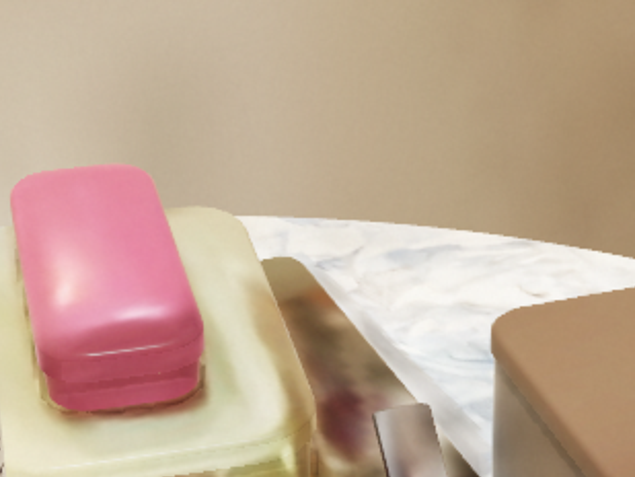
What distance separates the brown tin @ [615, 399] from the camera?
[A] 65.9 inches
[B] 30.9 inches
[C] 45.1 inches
[B]
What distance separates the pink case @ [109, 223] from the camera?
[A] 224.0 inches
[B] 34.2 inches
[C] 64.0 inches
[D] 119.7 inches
[B]
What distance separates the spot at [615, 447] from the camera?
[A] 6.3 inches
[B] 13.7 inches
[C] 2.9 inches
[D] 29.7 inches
[D]
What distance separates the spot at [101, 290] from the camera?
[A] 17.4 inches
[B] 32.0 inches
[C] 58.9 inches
[B]
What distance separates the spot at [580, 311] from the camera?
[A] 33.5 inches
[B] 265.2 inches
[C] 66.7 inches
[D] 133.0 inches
[A]
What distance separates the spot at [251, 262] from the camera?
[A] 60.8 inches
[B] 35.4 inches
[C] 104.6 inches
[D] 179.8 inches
[B]
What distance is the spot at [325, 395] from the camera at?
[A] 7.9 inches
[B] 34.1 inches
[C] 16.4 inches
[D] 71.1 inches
[B]
